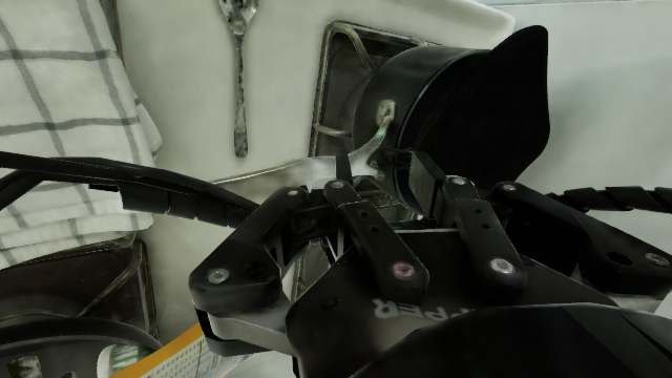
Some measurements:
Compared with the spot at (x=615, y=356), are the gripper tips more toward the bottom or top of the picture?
top
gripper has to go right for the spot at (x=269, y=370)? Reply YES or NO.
NO
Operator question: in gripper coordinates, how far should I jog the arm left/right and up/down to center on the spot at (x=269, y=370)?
left: 0.122 m / down: 0.398 m
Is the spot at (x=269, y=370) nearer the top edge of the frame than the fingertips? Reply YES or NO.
NO
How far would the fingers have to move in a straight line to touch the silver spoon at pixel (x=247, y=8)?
0.190 m
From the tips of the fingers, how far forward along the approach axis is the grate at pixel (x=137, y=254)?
0.071 m
